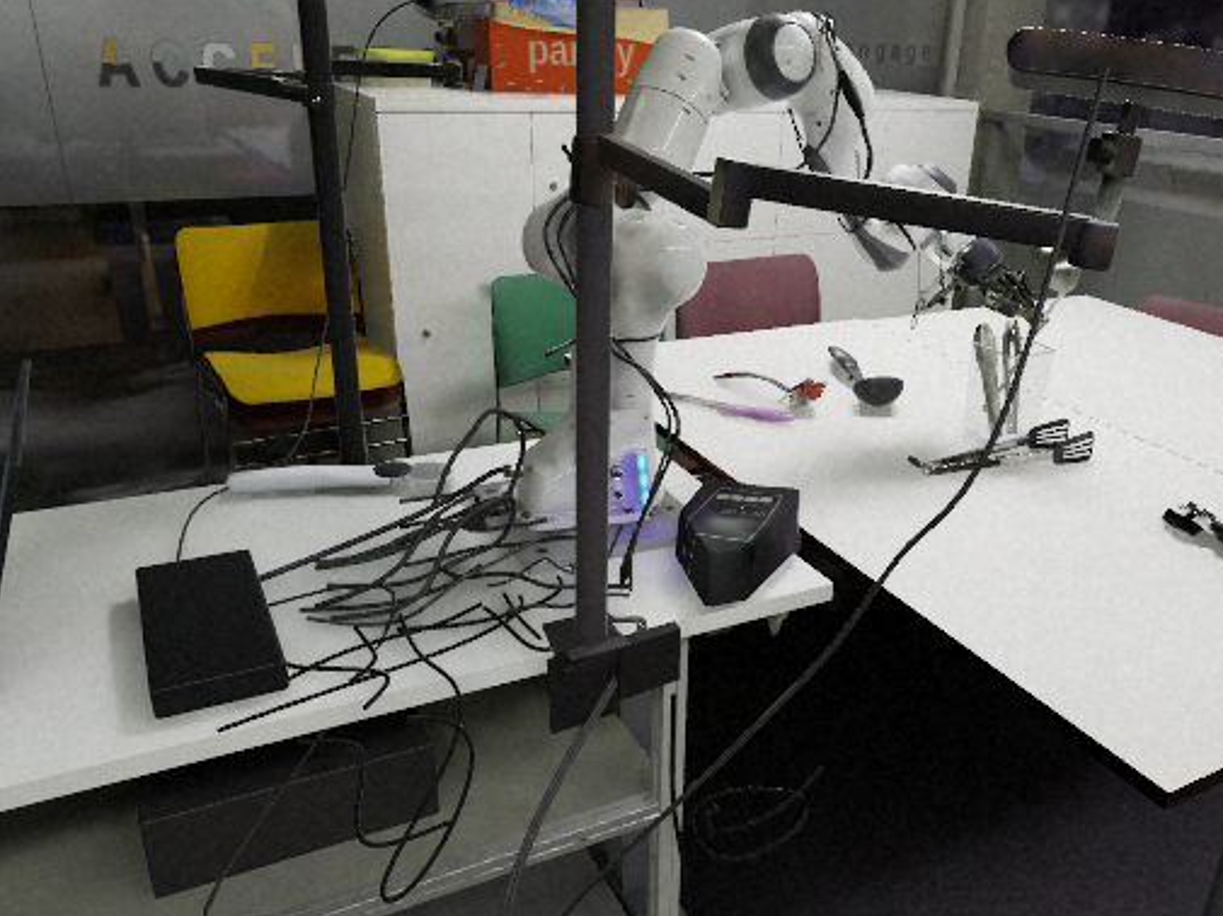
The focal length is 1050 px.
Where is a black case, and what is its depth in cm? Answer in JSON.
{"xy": [751, 536], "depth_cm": 124.4}
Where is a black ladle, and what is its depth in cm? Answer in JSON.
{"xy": [863, 386], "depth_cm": 191.4}
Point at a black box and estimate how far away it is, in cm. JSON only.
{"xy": [221, 619], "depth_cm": 109.6}
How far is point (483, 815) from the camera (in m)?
1.33
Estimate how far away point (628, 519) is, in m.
1.38
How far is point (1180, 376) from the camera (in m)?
2.23
